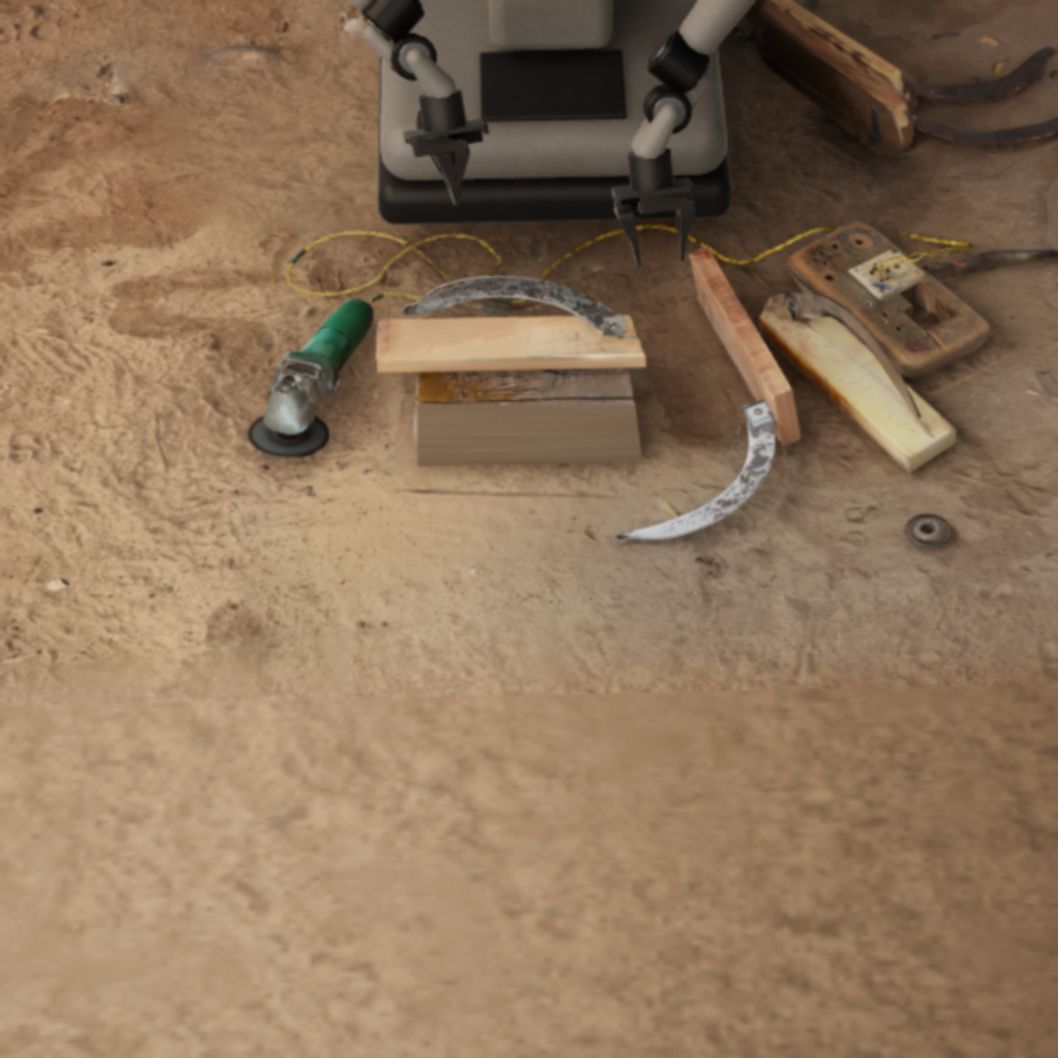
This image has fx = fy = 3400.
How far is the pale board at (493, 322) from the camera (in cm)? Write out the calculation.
Real size ~ 33.3 cm
Edges: (377, 325), (631, 320)
Apparent size = sqrt((631 - 377)**2 + (325 - 320)**2) = 254 px
Depth = focal length * real size / apparent size = 3400 * 33.3 / 254 = 445.7 cm
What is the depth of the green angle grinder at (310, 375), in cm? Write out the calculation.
Real size ~ 8.3 cm
Edges: (279, 362), (337, 387)
Apparent size = sqrt((337 - 279)**2 + (387 - 362)**2) = 63 px
Depth = focal length * real size / apparent size = 3400 * 8.3 / 63 = 447.9 cm
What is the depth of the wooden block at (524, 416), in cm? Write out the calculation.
Real size ~ 28.8 cm
Edges: (413, 419), (636, 414)
Apparent size = sqrt((636 - 413)**2 + (419 - 414)**2) = 223 px
Depth = focal length * real size / apparent size = 3400 * 28.8 / 223 = 439.1 cm
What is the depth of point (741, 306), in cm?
451.7
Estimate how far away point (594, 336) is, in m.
4.432
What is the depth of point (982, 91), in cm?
496.4
